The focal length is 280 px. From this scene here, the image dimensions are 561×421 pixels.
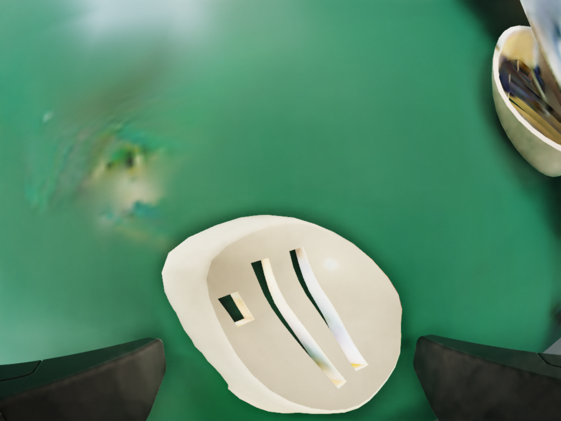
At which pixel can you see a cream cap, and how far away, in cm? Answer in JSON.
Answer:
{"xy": [209, 261], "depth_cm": 6.0}

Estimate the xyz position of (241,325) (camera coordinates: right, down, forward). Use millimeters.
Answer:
(-10, 30, 68)

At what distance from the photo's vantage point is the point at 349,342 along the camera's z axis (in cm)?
6.3

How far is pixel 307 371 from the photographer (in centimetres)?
6.2

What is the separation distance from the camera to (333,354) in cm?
6.3

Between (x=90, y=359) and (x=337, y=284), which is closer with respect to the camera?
(x=90, y=359)

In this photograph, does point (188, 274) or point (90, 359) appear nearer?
point (90, 359)

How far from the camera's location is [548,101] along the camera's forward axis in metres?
0.071

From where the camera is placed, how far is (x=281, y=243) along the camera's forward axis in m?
0.066

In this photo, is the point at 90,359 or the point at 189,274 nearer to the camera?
the point at 90,359

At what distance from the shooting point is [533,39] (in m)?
0.061

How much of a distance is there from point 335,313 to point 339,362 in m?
0.013

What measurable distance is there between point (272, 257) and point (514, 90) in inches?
4.22

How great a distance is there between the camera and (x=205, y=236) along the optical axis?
6.3 cm

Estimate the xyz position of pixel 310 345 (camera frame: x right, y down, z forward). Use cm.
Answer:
(0.8, 3.5, 6.7)

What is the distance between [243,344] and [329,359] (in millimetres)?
22

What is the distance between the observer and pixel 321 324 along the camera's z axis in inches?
2.60

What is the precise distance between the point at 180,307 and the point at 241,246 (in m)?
0.027
